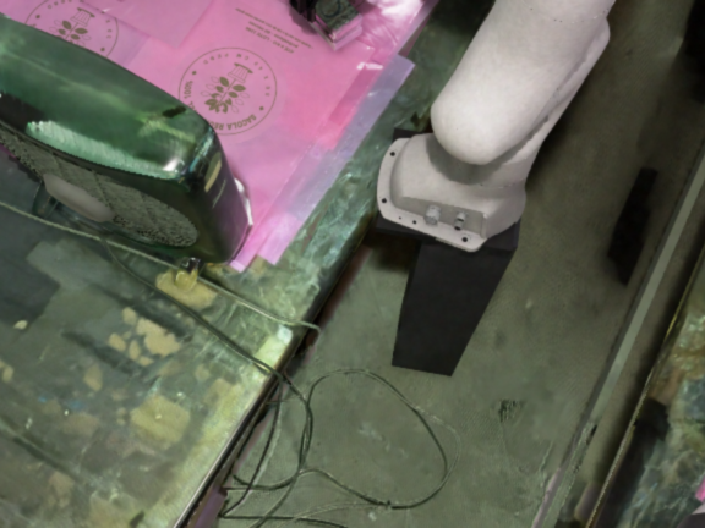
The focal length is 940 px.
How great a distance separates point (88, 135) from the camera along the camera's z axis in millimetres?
1040

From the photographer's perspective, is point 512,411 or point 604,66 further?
point 604,66

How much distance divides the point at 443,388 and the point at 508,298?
0.886 ft

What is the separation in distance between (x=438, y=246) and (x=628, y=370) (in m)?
0.916

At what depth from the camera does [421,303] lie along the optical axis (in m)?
1.718

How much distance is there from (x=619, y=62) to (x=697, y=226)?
486 millimetres

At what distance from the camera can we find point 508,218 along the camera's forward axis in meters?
1.373

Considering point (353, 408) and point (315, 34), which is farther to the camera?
point (353, 408)

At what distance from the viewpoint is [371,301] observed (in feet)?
7.263

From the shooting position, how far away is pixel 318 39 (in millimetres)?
1513

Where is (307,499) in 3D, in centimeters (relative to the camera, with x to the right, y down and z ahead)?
(-9.8, 51.5, 204.8)

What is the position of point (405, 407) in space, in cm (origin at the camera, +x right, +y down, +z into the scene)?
(12.1, 32.6, 212.6)

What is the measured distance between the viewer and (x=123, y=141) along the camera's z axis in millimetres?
1036

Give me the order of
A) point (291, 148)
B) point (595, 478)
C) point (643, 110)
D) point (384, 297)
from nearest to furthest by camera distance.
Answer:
point (291, 148)
point (595, 478)
point (384, 297)
point (643, 110)

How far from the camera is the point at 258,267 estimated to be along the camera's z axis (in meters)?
1.377

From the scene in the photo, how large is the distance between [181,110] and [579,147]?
1535 millimetres

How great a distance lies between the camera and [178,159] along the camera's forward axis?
3.386ft
